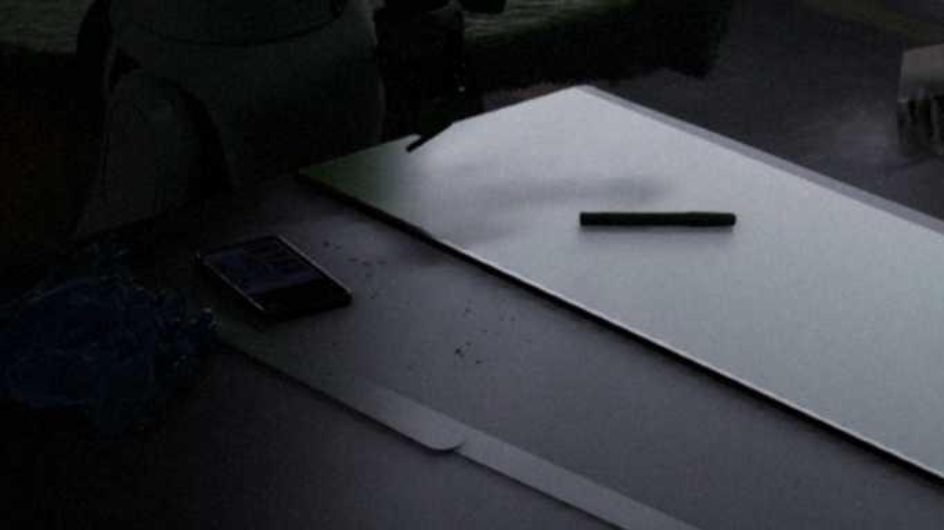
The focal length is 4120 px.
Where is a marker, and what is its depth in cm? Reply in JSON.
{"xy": [595, 220], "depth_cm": 344.8}
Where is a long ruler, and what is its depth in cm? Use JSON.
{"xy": [543, 482], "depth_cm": 300.3}
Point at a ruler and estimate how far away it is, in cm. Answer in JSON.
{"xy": [244, 336], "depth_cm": 329.5}
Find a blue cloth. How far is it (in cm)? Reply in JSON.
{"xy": [76, 352], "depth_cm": 323.4}
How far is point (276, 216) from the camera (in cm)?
355.5
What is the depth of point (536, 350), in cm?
323.8
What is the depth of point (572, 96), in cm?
376.1
